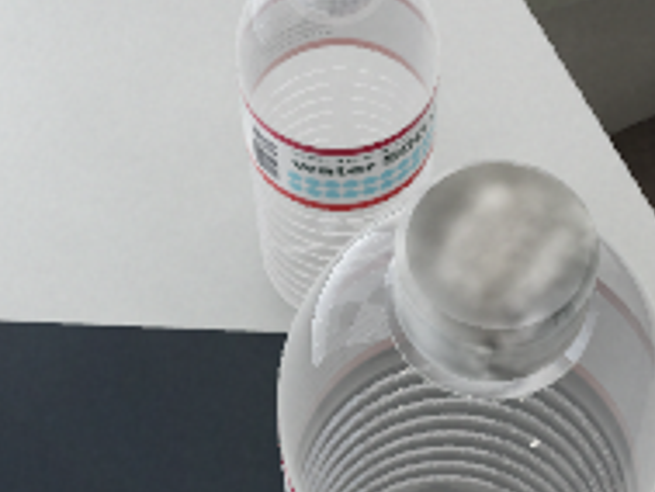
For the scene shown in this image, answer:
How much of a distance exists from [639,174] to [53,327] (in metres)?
1.154

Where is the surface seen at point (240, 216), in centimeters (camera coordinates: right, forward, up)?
(-3.4, 69.2, 1.1)

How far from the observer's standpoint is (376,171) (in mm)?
560

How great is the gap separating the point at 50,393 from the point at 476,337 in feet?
0.752

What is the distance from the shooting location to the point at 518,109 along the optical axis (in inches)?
27.97

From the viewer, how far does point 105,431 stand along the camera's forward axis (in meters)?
0.432

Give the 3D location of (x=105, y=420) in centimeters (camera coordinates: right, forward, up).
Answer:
(-5.4, 43.3, -4.3)

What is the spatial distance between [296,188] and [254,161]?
20 mm

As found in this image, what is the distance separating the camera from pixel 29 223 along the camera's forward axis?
693mm

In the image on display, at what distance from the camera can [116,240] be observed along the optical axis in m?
0.688

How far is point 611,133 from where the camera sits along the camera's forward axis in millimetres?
1563

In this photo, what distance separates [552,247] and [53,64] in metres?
0.519

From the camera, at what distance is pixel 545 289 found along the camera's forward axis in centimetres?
22.8

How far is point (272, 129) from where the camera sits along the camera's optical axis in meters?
0.548

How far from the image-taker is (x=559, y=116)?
709mm

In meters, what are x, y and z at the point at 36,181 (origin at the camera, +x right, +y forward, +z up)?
(-0.114, 0.701, 0.025)
